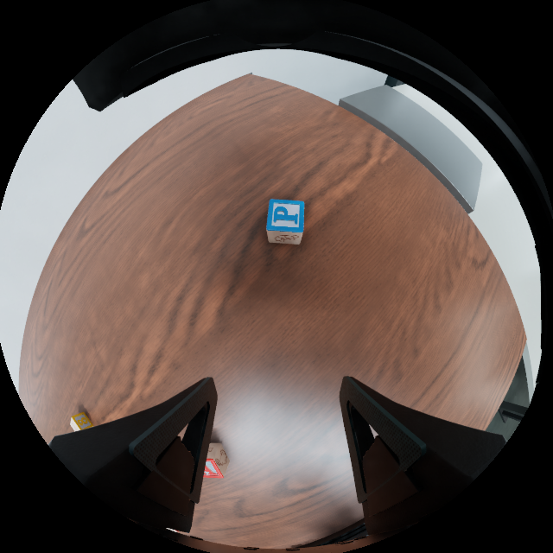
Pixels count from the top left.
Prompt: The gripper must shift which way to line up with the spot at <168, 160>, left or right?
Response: left

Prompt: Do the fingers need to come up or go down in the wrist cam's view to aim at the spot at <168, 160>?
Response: up

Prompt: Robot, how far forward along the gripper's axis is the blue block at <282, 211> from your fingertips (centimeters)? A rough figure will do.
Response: 10 cm

